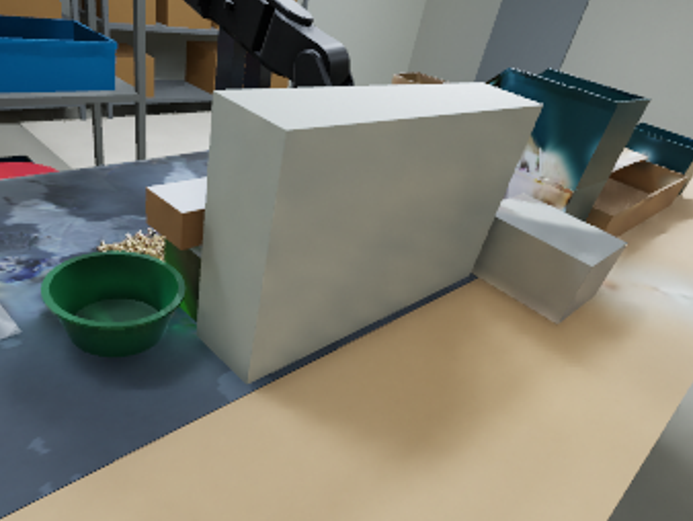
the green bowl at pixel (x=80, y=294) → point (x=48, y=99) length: 191.5 centimetres
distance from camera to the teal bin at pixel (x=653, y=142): 120.4 centimetres
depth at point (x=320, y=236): 40.2 centimetres
